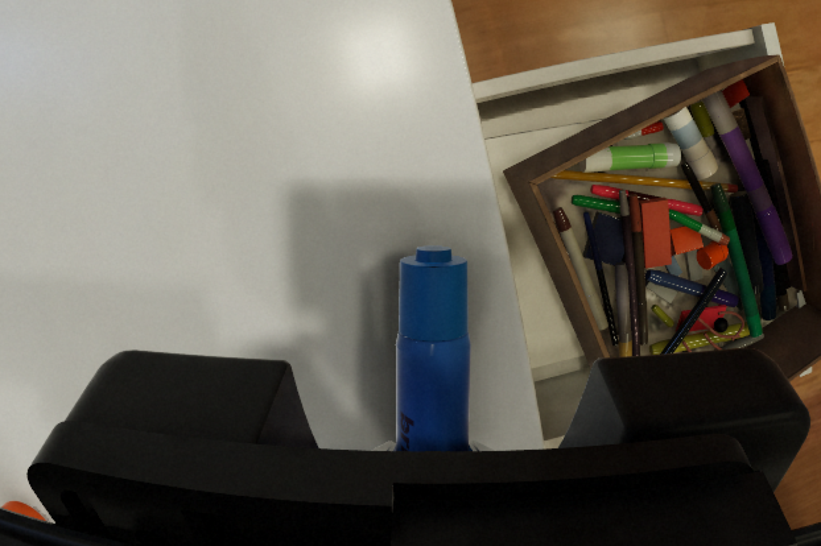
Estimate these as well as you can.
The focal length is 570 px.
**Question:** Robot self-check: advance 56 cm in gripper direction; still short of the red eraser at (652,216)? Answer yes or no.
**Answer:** No

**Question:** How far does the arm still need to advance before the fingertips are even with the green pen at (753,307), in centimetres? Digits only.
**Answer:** 23

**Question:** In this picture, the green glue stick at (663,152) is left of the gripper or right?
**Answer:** right

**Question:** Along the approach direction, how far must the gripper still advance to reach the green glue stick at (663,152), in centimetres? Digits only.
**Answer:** 27

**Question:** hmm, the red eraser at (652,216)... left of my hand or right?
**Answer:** right

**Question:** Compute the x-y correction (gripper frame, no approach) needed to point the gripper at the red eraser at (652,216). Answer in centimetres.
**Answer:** right 17, down 5

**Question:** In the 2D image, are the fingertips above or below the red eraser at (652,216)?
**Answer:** Below

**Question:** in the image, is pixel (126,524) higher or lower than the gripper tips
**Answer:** Lower

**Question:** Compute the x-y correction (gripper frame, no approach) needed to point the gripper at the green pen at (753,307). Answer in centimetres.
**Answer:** right 27, down 12

